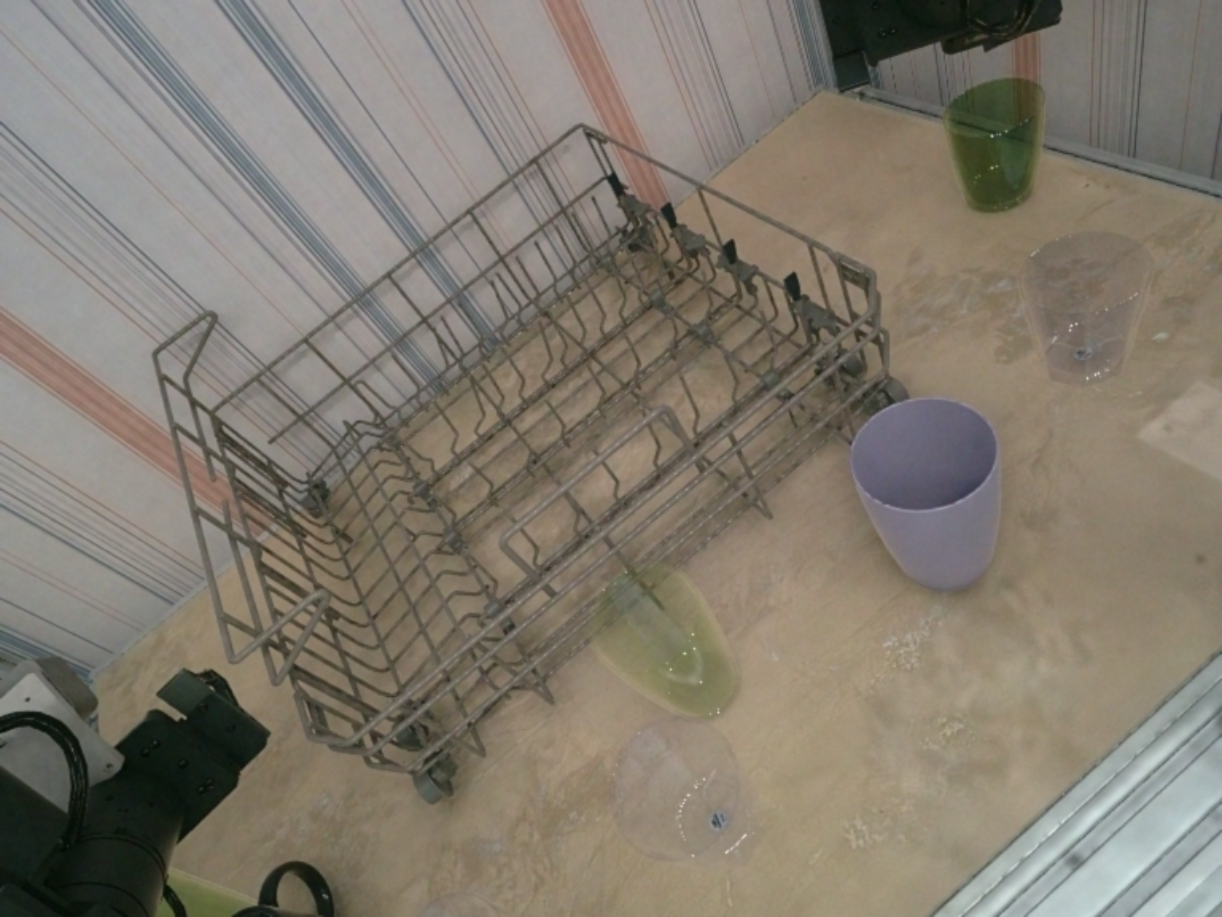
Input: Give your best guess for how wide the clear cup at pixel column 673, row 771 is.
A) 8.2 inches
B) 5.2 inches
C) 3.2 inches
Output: C) 3.2 inches
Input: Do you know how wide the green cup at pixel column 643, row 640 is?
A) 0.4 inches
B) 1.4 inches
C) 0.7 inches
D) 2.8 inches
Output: D) 2.8 inches
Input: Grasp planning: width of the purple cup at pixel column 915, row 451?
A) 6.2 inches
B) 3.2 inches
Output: B) 3.2 inches
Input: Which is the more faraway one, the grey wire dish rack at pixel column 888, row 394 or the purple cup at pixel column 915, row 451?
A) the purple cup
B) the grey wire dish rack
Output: B) the grey wire dish rack
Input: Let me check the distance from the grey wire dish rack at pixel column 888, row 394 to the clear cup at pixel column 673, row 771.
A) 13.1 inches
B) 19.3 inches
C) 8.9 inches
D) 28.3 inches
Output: A) 13.1 inches
